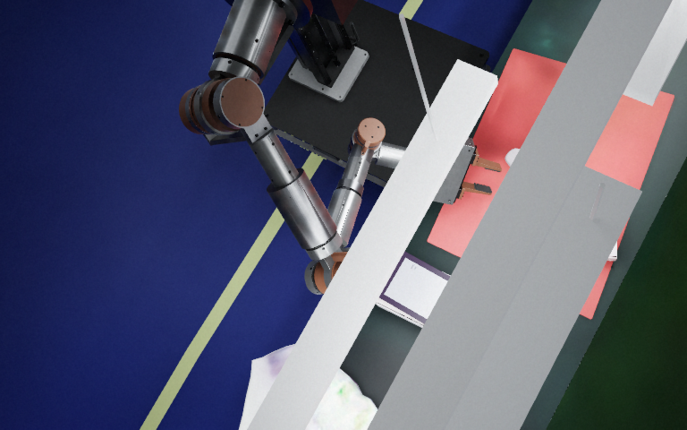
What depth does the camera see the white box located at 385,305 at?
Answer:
Estimated at 1.65 meters.
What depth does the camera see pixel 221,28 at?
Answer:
Estimated at 2.87 meters.
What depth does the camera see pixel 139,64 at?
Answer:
Estimated at 2.90 meters.
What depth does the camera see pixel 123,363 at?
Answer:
Estimated at 2.59 meters.
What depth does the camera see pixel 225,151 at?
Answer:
Estimated at 2.72 meters.
